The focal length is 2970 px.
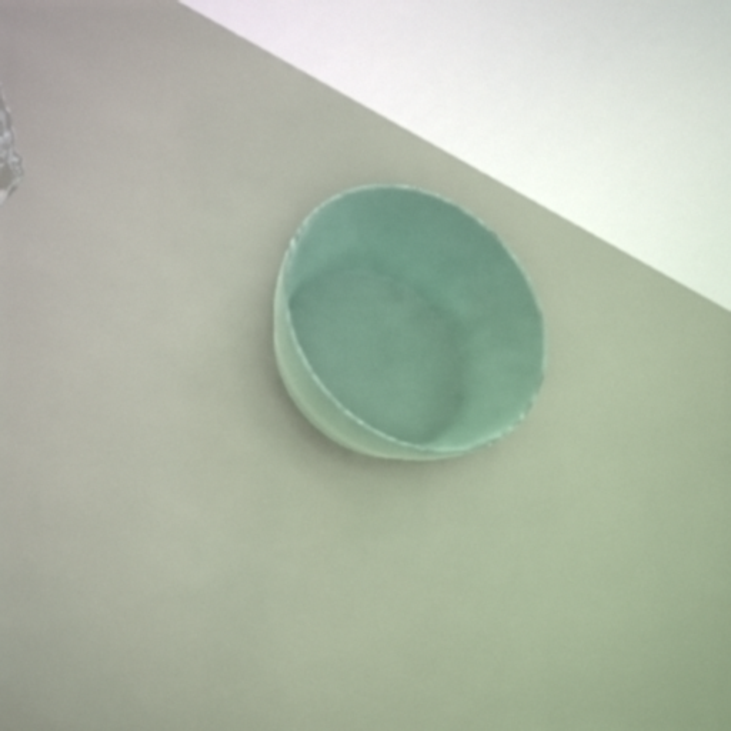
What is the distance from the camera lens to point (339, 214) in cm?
137.0

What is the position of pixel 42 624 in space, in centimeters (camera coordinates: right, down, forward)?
(-13.8, 11.1, 127.2)

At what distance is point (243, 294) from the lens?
1.387 meters

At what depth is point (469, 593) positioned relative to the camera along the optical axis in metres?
1.375

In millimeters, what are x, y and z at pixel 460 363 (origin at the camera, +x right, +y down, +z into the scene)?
(45, -1, 1408)

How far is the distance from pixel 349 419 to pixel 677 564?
0.213 m

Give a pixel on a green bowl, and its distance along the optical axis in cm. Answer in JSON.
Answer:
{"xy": [413, 279], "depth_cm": 141.1}

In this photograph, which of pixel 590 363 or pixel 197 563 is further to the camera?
pixel 590 363

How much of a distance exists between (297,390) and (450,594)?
122 millimetres

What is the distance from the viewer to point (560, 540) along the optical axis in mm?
1409

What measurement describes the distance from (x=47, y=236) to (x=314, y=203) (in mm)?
142

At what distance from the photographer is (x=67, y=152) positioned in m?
1.377

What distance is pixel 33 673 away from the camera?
1.261 metres

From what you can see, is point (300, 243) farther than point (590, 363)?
No

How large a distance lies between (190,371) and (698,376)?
0.279m

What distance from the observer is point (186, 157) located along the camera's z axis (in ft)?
4.609

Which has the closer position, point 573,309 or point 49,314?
point 49,314

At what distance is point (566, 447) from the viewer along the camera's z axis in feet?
4.703
